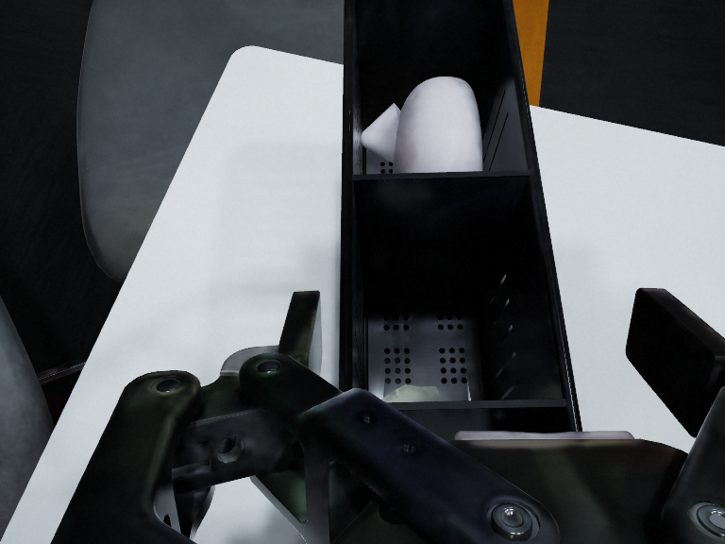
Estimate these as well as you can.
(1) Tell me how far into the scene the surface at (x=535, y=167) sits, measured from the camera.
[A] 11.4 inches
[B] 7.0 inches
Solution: [B] 7.0 inches
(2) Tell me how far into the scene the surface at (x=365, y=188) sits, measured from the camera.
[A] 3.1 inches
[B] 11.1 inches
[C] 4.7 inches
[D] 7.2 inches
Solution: [D] 7.2 inches
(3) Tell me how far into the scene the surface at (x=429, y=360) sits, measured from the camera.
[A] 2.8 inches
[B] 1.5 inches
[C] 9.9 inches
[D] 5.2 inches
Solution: [C] 9.9 inches
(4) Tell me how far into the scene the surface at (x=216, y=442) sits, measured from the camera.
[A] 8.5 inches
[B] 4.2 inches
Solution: [B] 4.2 inches
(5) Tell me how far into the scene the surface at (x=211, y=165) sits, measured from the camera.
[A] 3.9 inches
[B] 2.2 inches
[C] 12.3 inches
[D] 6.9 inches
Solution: [C] 12.3 inches
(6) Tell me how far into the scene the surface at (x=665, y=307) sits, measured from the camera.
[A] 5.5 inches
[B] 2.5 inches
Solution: [A] 5.5 inches
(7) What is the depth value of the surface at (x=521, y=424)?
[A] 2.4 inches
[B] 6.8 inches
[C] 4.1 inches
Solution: [B] 6.8 inches
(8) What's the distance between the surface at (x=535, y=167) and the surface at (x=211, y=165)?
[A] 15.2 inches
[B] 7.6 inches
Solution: [B] 7.6 inches
